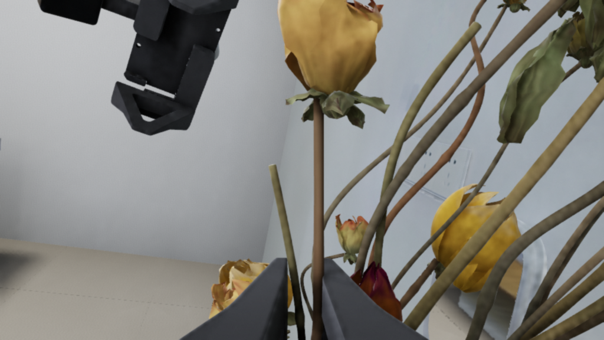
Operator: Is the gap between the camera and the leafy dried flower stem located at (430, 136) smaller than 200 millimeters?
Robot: yes
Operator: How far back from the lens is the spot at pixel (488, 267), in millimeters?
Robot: 172 millimeters
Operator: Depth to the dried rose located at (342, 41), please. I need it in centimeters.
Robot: 6.2 centimeters
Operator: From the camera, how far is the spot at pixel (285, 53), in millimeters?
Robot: 73 millimeters
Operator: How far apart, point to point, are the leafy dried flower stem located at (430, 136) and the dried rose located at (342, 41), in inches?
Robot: 2.2 inches
